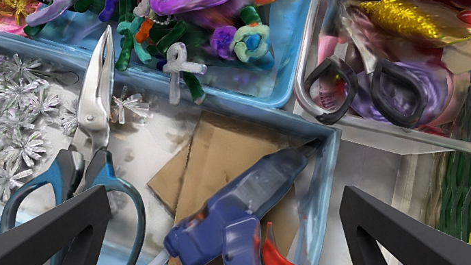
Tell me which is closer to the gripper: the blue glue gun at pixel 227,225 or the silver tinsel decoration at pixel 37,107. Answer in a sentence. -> That's the blue glue gun.
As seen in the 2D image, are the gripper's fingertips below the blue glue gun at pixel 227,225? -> No.
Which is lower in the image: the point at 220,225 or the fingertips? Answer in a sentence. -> The point at 220,225 is lower in the image.
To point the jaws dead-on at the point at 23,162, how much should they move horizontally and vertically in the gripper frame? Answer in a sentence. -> Shift 6.5 in left and 2.5 in down.
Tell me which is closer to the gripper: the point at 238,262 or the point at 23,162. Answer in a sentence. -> That's the point at 238,262.
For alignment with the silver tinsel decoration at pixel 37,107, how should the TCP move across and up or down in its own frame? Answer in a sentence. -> Move 6.3 in left and 1.0 in down.
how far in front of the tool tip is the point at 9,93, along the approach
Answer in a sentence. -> That'd be 5.6 in.
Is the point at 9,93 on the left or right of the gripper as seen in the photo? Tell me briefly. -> Left, that's it.
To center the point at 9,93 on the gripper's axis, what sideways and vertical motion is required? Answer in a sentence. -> You'd move 7.2 in left and 0.6 in down.
